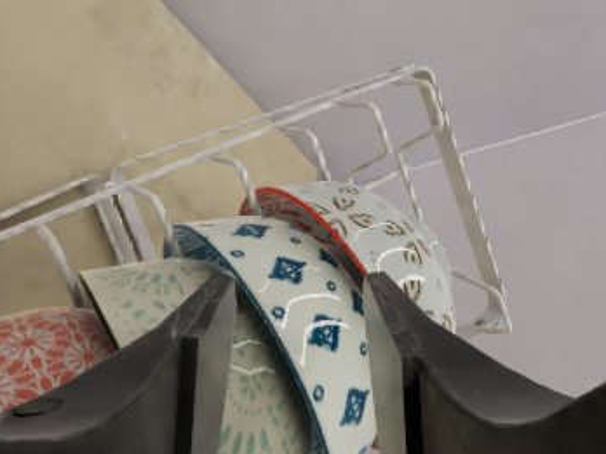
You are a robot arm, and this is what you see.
(1) depth from camera for the spot at (37, 14)
Use centimetres. Answer in a sentence.
Solution: The distance from the camera to the spot at (37, 14) is 35.7 cm.
(2) Work out how far the spot at (54, 79) is from the camera's viewpoint. Use centimetres. Answer in a sentence.
Solution: The image puts the spot at (54, 79) at a depth of 36.0 cm.
(3) Please tell me the depth of the white wire dish rack at (105, 209) as seen from the camera. Use centimetres. Answer in a sentence.
Solution: In this image, the depth of the white wire dish rack at (105, 209) is roughly 36.6 cm.
(4) Find the real distance, not the image one, between the spot at (91, 164) and the white wire dish rack at (105, 209). Use centimetres. Answer in a sentence.
Solution: A straight line from the spot at (91, 164) to the white wire dish rack at (105, 209) would be 3.2 cm long.
(5) depth of the spot at (82, 2)
Use centimetres. Answer in a sentence.
Solution: Looking through the camera, the spot at (82, 2) is about 39.4 cm away.
(6) Of the two, the spot at (246, 94) and the spot at (91, 164), which one is farther back? Answer in a sentence.
Solution: When the spot at (246, 94) and the spot at (91, 164) are compared by camera distance, the farther is the spot at (246, 94).
(7) What is the distance between the camera and the spot at (108, 138)? Use centimetres. Answer in a sentence.
Solution: The depth of the spot at (108, 138) is 39.2 cm.
(8) Measure the straight-line distance from the spot at (361, 425) to the spot at (246, 94). Use centimetres. Answer in a sentence.
Solution: The spot at (361, 425) and the spot at (246, 94) are 42.5 cm apart.
